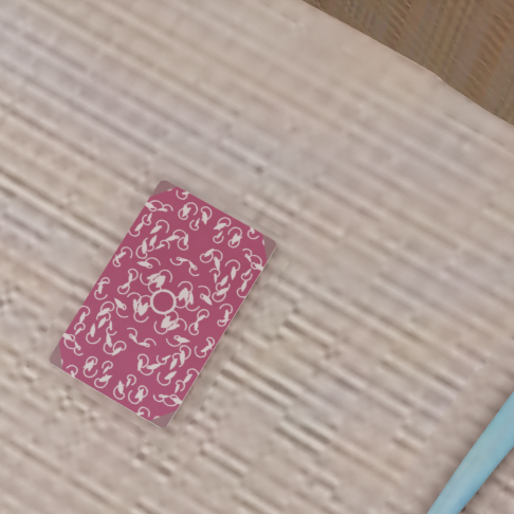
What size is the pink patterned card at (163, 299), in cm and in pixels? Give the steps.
Physical size ≈ 9.5 cm
Opposite edges: (105, 396), (219, 209)
Size in pixels = √((219 - 105)² + (396 - 209)²) = 219 px
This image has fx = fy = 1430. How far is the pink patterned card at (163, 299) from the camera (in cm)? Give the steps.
Depth = focal length × physical size / size in pixels = 1430 × 9.5 / 219 = 62.0 cm
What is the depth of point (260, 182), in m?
0.620
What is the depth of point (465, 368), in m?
0.600
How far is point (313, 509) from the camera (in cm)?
59.1
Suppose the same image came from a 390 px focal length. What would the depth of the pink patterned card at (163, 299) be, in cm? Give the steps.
Depth = focal length × physical size / size in pixels = 390 × 9.5 / 219 = 16.9 cm
